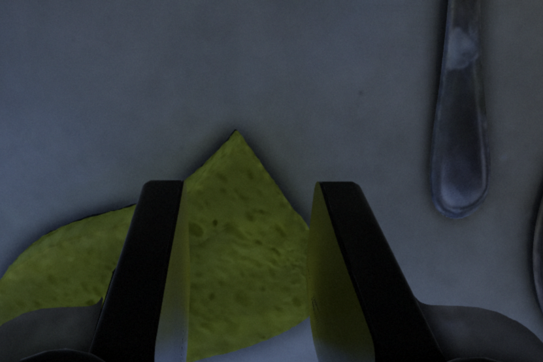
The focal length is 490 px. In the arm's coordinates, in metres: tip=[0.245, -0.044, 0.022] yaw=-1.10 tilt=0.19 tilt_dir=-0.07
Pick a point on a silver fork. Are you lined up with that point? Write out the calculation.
Silver fork: at (453, 135)
Going straight down, the gripper lands at: (212, 115)
Offset right in the image ~ 0.090 m
Offset up in the image ~ -0.008 m
Image right, in the arm's axes = (cos(yaw), sin(yaw)) = (cos(-1.10), sin(-1.10)) = (0.454, -0.891)
Image up, in the arm's axes = (-sin(yaw), cos(yaw)) = (0.891, 0.454)
Move = offset right * image right + offset up * image up = 0.090 * (0.454, -0.891) + (-0.008) * (0.891, 0.454) = (0.034, -0.084) m
Target = tip + move = (0.245, -0.044) + (0.034, -0.084) = (0.279, -0.128) m
Distance to move = sqrt(0.034**2 + (-0.084)**2) = 0.091 m
Lined up (within 0.02 m)? 0.091 >= 0.02, so no
